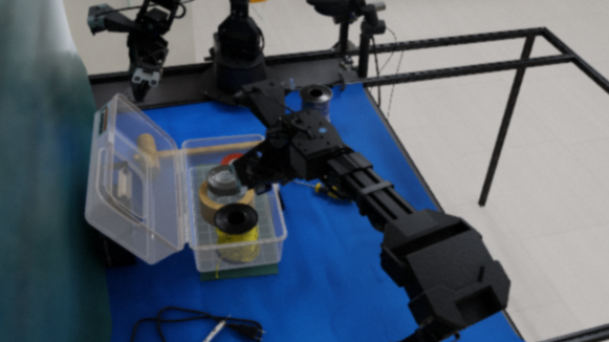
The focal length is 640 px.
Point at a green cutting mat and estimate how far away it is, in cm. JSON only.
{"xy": [237, 273], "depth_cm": 118.6}
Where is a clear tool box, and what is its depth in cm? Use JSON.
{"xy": [153, 199], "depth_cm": 127.3}
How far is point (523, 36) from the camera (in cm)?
198.0
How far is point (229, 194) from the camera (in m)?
1.267
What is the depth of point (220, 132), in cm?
152.1
